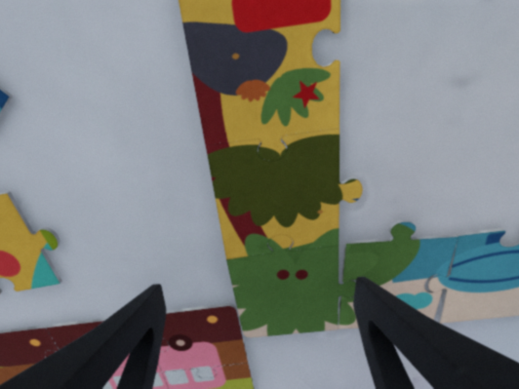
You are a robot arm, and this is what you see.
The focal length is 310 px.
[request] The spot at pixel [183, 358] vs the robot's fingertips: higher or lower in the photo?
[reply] lower
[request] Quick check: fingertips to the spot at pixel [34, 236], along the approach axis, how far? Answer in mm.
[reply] 34 mm
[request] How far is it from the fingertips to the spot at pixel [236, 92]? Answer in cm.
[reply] 7.5 cm
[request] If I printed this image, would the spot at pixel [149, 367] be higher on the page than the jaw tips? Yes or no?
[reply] no
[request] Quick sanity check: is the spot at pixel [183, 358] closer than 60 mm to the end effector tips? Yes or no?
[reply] no
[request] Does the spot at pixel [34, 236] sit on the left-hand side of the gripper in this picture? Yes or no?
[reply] yes
